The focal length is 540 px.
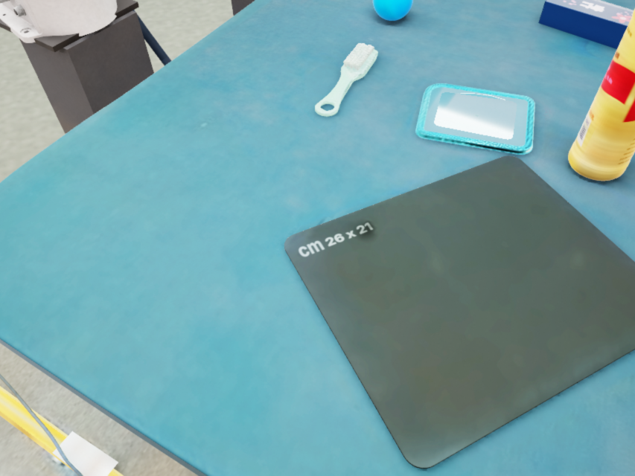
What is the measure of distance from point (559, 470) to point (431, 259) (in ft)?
0.688

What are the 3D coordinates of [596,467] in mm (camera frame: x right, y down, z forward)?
(208, 171, 399)

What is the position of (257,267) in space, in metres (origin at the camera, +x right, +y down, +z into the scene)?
(-0.060, 0.029, 0.530)

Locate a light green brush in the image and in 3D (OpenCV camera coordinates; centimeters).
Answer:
(356,64), at (5.4, -23.9, 73.5)

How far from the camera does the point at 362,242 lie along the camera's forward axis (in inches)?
21.38

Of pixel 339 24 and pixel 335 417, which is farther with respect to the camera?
pixel 339 24

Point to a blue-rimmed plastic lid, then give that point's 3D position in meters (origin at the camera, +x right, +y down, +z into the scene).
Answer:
[444,111], at (0.160, -0.159, 0.676)

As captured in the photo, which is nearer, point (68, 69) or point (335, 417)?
point (335, 417)

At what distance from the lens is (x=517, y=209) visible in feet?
1.862

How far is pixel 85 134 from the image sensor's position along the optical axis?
676 millimetres

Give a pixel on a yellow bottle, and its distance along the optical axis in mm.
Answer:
(632, 105), 517 mm

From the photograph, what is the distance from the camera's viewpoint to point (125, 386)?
0.451 metres

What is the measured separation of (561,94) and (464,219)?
0.916ft

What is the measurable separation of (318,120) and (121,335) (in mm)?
357

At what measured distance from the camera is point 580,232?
544 millimetres

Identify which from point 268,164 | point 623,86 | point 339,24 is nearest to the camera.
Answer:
point 623,86

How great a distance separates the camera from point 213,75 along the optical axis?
755 millimetres

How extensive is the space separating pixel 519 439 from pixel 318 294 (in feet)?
0.679

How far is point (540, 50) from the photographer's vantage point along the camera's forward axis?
0.774 metres

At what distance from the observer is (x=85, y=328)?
490 mm
